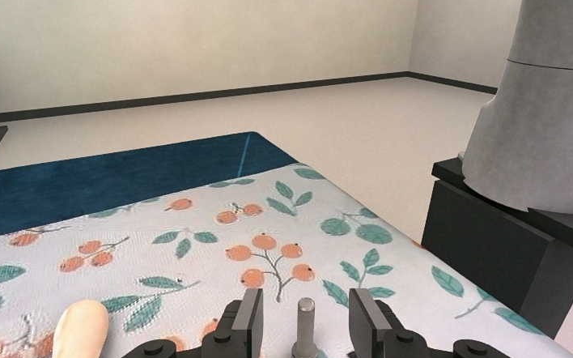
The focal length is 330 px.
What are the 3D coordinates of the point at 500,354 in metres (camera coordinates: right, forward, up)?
(0.059, 0.091, -0.048)

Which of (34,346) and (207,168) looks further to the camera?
(207,168)

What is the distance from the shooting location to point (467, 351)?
92 millimetres

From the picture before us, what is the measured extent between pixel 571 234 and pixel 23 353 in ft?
1.466

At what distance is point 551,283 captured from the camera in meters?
0.367

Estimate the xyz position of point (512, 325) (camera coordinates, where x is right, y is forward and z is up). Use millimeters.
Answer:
(157, 229, -101)

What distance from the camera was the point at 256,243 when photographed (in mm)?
308

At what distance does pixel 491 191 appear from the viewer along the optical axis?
0.360m

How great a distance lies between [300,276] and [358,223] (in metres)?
0.099

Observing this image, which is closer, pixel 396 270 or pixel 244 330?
pixel 244 330

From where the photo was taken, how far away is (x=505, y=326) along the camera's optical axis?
227 mm

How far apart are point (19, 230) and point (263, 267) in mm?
256

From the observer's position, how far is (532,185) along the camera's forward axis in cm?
33.3

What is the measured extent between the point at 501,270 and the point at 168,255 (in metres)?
0.354

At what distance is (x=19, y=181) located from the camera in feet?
1.409

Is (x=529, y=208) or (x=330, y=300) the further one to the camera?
(x=529, y=208)

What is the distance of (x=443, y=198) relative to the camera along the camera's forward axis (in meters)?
0.421

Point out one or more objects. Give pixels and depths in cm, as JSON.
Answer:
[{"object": "silver bolt", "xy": [305, 330], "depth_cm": 18.8}, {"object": "wooden toy hammer", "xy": [87, 324], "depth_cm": 20.1}]
